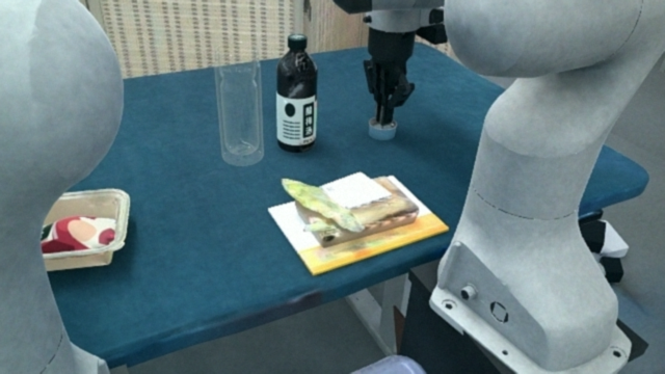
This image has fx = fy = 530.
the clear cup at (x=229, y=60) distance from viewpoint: 74.5cm
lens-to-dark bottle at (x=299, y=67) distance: 80.3cm
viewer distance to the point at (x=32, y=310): 32.8cm
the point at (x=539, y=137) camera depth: 47.4cm
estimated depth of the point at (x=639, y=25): 41.5cm
